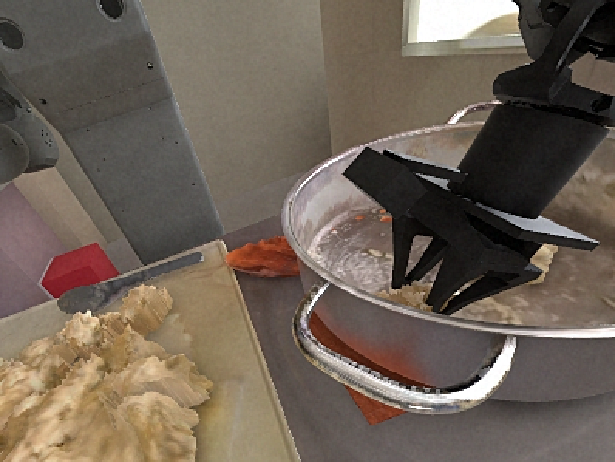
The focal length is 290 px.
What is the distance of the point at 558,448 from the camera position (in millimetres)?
201

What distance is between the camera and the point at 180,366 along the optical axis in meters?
0.213

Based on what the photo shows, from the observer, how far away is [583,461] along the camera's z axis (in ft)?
0.640

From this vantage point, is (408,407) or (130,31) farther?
(130,31)

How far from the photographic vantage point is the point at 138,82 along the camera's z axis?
39.6 cm

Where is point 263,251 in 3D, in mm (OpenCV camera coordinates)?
(-73, 36, 402)

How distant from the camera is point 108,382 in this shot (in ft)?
0.730

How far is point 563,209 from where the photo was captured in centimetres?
39.0

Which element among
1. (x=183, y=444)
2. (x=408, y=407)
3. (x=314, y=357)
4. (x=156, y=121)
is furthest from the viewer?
(x=156, y=121)

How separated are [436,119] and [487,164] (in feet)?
5.993

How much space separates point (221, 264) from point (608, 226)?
1.369 ft

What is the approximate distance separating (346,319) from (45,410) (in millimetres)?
264

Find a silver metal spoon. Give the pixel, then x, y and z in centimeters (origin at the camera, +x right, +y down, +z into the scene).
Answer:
(74,297), at (-34.0, 9.8, 34.2)

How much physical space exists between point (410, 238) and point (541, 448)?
0.517ft

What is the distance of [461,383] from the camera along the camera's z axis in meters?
0.142

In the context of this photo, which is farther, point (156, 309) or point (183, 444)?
point (156, 309)

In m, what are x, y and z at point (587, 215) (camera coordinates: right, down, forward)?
(0.273, -0.005, 0.372)

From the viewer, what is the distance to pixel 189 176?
0.504 meters
